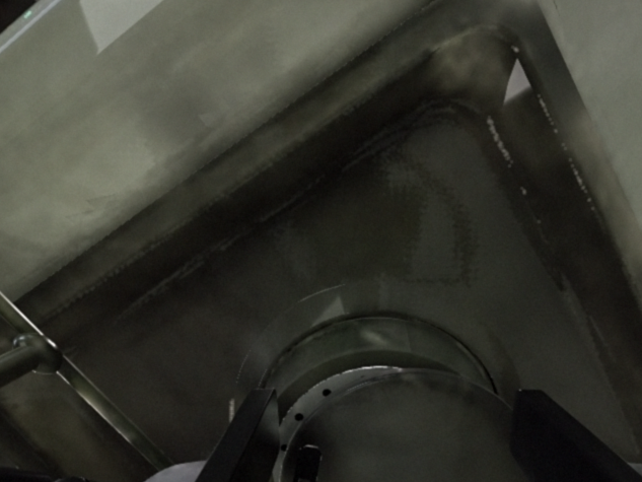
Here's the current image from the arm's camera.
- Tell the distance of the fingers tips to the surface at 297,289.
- 5.3 centimetres from the fingertips.
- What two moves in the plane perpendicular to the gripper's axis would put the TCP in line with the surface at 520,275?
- It's 5.2 centimetres right and 3.8 centimetres up in the gripper's frame.
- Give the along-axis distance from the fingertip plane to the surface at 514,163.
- 2.3 centimetres.
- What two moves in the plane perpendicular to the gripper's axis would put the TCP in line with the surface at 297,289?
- You'd move 3.3 centimetres left and 3.2 centimetres up.
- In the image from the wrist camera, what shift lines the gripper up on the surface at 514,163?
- It needs 4.4 centimetres right and 7.7 centimetres up.
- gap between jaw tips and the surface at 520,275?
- My estimate: 6.9 centimetres.
